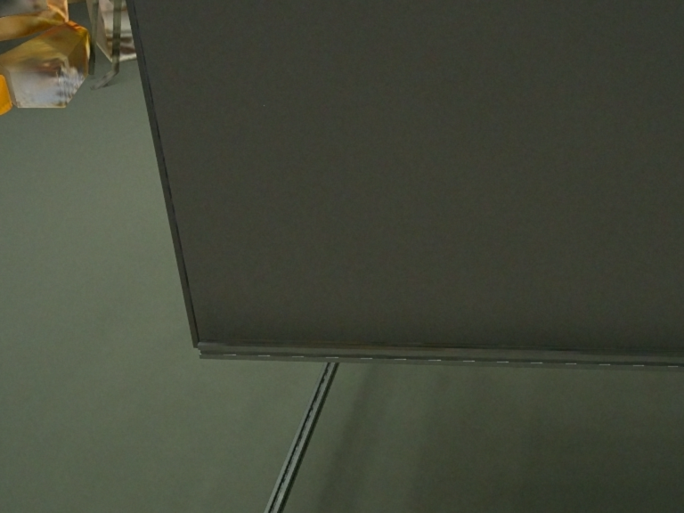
Q: Tell me if the spot at pixel x=584, y=264 is nearer to the camera than 1.2 metres.
(a) Yes
(b) No
A: (b) No
Q: What distance is the spot at pixel x=188, y=276 from the camera at?
(a) 3.9 metres
(b) 12.4 metres
(c) 6.9 metres
(d) 2.2 metres
A: (d) 2.2 metres
Q: please estimate depth for the spot at pixel x=199, y=39
(a) 0.7 metres
(b) 1.2 metres
(c) 2.0 metres
A: (c) 2.0 metres
Q: Which is the far one, the spot at pixel x=286, y=492 or the spot at pixel x=678, y=181?
(a) the spot at pixel x=678, y=181
(b) the spot at pixel x=286, y=492
A: (b) the spot at pixel x=286, y=492
Q: What's the camera depth reading for the spot at pixel x=245, y=349?
(a) 2.2 metres
(b) 0.8 metres
(c) 0.5 metres
(d) 1.3 metres
A: (a) 2.2 metres
